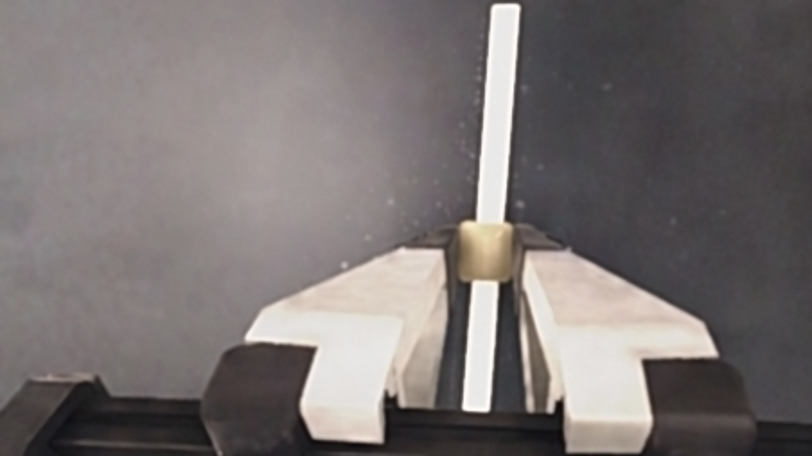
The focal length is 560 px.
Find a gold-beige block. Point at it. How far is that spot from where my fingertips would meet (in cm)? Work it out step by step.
Where the fingertips would meet: at (486, 233), depth ≈ 16.3 cm
Gold-beige block: at (480, 264), depth ≈ 16.0 cm
Ahead = object depth − fingertip depth = 16.0 − 16.3 = -0.3 cm
Right of the fingertips ≈ -0.2 cm
Down from the fingertips ≈ 0.9 cm
Total distance = √(ahead² + right² + down²) = √((-0.3)² + (-0.2)² + 0.9²) = 1.0 cm
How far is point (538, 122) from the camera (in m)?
0.194
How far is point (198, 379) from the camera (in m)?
0.212
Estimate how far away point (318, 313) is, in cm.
9.3
